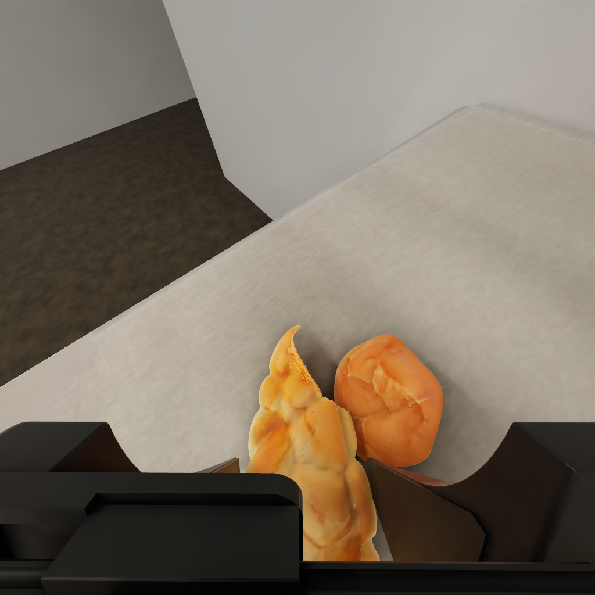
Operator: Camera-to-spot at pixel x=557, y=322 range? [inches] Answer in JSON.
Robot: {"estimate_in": 7.8}
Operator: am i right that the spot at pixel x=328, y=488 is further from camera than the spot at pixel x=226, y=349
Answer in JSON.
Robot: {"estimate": false}
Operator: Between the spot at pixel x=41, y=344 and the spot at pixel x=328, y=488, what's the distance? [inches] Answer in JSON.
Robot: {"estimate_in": 62.3}
